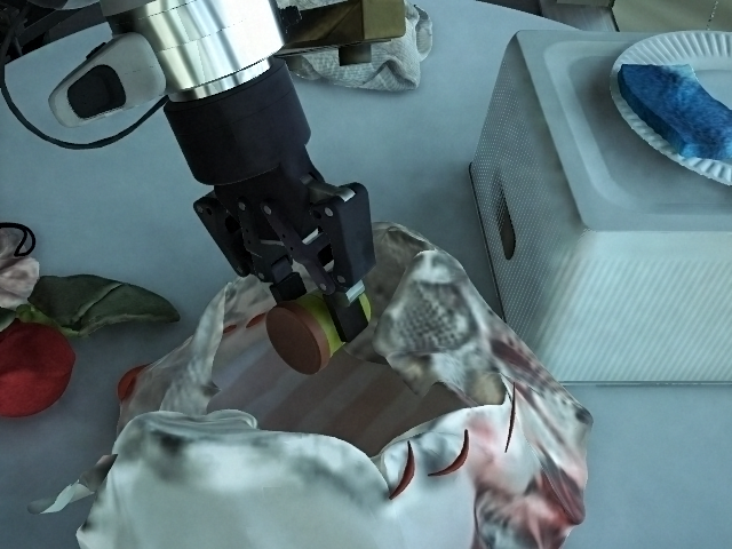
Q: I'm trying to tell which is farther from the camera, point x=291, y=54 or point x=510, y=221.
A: Point x=510, y=221, it's more distant.
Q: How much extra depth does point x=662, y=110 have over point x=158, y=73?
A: The gap is 20.6 centimetres.
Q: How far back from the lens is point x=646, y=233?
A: Somewhere near 54.1 centimetres.
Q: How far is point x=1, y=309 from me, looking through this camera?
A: It's 57.2 centimetres away.
